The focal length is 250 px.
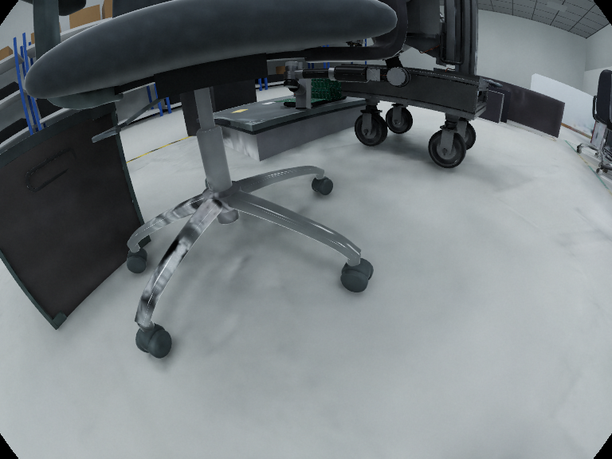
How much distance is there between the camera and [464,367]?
0.297 metres

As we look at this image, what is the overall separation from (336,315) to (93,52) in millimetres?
462

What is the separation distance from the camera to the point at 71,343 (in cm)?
32.8

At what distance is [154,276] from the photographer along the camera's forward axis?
34.7cm

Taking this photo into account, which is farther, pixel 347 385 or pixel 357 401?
pixel 347 385

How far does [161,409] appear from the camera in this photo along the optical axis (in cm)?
26.5

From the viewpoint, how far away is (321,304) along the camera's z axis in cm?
42.9

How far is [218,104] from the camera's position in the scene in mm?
1320

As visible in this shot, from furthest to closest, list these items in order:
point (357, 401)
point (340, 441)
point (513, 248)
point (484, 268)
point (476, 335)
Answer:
point (513, 248) > point (484, 268) > point (476, 335) > point (357, 401) > point (340, 441)

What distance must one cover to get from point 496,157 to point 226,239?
4.364 ft

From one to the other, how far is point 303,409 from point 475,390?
25.5 centimetres

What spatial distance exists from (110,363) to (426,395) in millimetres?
523

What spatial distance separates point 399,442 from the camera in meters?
0.228

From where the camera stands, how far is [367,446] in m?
0.230

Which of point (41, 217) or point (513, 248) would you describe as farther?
point (513, 248)

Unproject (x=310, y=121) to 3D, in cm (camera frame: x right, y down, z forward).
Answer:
(2.1, -51.3, 113.0)

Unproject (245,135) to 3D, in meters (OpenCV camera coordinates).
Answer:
(-0.256, -0.399, 1.009)

